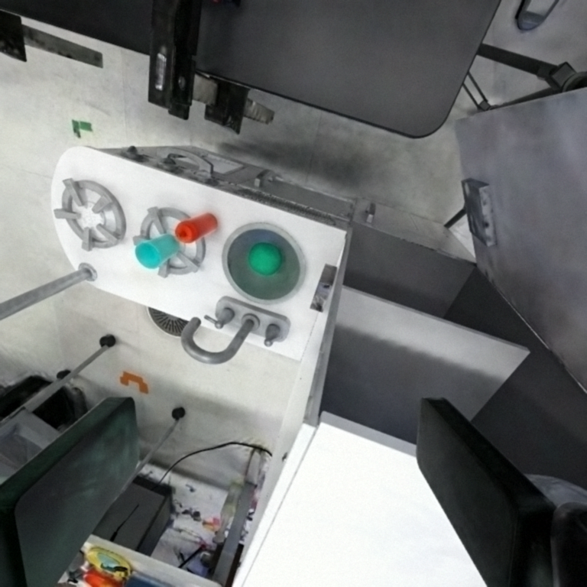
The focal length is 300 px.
Q: Checking: how far is the green ball at (x=270, y=260) from my camera right now?
Options: 22.2 in | 5.4 in | 45.1 in | 10.9 in
A: 22.2 in
Q: Which one is farther, camera-wise: the faucet spout at (x=186, y=340) or point (x=306, y=316)?
Options: point (x=306, y=316) | the faucet spout at (x=186, y=340)
A: point (x=306, y=316)
Q: I'd like to know the distance between point (x=314, y=211) and the green ball at (x=270, y=260).
Options: 8.9 in | 4.9 in
A: 4.9 in
Q: Any idea how far the faucet spout at (x=186, y=340) is from the teal cup at (x=160, y=247)?
Options: 30.0 in | 6.6 in | 64.3 in | 14.0 in
A: 6.6 in
